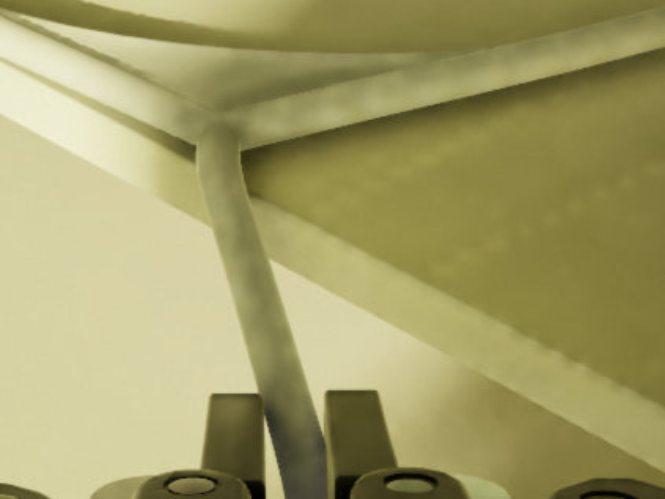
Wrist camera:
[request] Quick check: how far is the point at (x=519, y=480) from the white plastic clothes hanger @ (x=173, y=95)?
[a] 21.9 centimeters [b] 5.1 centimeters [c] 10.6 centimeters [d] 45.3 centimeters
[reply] a
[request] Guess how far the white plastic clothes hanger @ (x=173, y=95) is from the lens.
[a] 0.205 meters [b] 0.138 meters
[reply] a
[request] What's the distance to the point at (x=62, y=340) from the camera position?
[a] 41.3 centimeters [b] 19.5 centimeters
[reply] a
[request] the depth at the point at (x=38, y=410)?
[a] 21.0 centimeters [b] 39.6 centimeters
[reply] b
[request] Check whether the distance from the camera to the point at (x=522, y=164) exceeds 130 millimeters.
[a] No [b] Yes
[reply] b
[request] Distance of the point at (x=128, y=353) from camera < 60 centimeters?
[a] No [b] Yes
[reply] b
